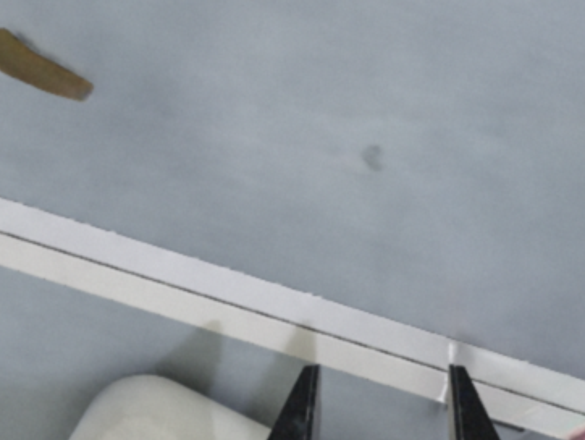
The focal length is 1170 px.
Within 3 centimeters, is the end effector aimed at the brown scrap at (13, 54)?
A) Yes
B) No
B)

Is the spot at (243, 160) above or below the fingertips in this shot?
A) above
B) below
A)

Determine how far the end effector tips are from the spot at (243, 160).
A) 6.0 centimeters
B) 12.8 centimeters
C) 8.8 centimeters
C)

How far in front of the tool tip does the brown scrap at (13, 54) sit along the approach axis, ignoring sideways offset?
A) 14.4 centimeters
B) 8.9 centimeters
B)

